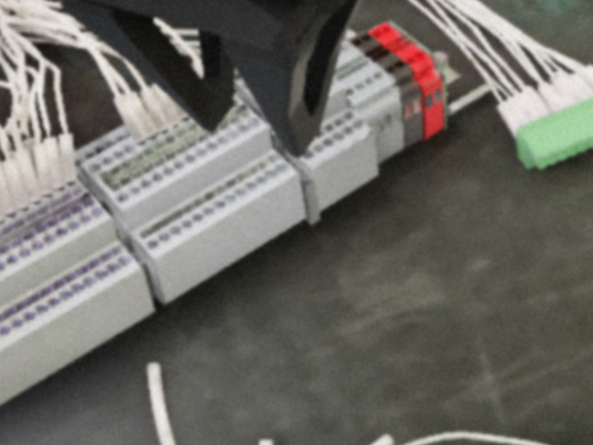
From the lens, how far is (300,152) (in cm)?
44.0

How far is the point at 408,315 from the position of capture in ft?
1.818

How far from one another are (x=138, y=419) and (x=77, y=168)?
105mm

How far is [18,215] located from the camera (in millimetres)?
544

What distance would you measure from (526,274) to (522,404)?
0.203ft

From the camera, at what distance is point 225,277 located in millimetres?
578

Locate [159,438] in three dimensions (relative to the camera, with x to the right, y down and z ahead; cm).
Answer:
(-4.9, 7.8, 52.8)

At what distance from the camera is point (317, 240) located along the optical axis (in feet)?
1.921

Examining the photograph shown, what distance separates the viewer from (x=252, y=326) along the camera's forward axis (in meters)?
0.560

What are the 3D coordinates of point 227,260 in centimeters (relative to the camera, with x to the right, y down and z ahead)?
(-2.7, 1.5, 56.5)

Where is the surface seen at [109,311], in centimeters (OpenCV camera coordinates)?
(-6.9, 3.3, 54.1)

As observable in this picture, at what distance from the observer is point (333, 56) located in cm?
42.8

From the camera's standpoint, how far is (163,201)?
55.0 cm

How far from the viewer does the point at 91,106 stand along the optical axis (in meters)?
0.656
